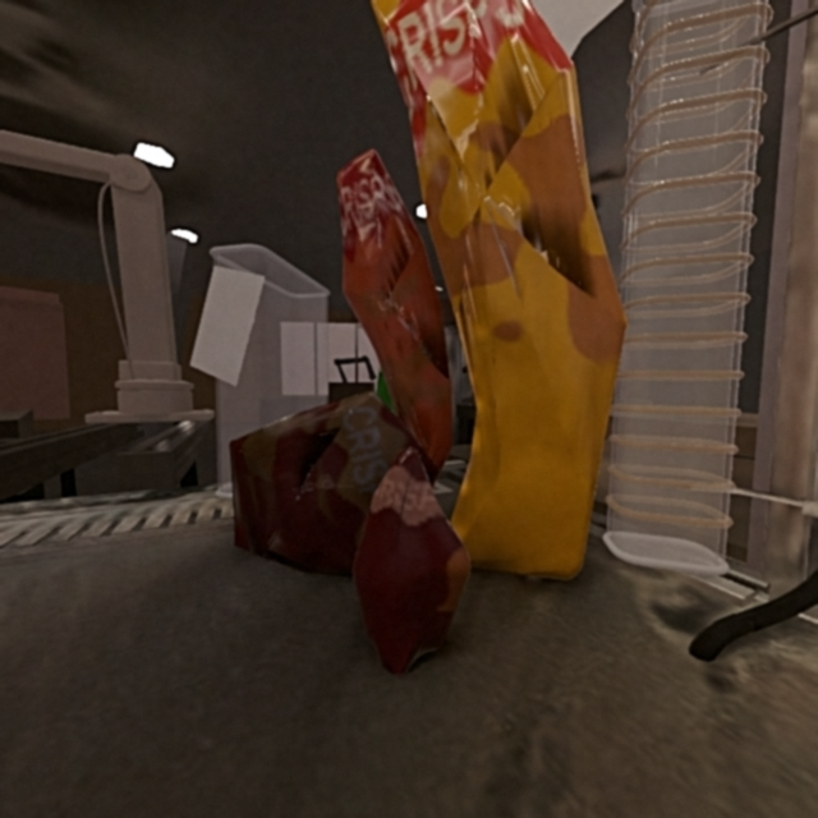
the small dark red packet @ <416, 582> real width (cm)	3.1
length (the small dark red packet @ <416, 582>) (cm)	4.7
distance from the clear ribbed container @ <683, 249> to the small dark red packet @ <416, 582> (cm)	14.9
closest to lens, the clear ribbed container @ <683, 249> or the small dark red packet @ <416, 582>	small dark red packet
